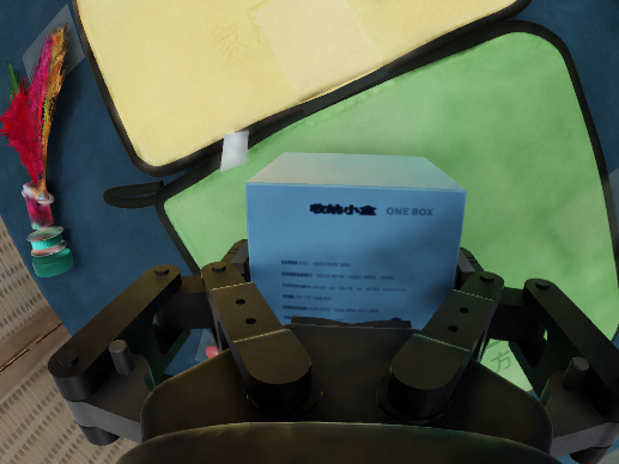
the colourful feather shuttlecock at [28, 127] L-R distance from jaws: 244 mm left
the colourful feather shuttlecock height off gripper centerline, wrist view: 64 mm up
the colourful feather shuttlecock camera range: 196 mm
